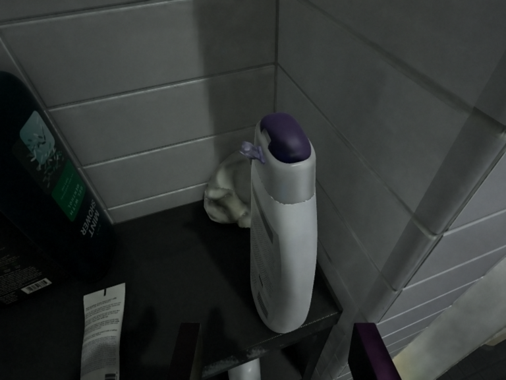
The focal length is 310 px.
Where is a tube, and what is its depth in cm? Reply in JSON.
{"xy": [107, 334], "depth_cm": 30.3}
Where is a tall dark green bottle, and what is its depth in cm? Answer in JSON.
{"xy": [82, 249], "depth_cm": 31.8}
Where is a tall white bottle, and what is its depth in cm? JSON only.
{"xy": [285, 190], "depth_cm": 17.7}
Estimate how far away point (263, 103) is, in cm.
36.5
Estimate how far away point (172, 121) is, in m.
0.34
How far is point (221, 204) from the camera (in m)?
0.41
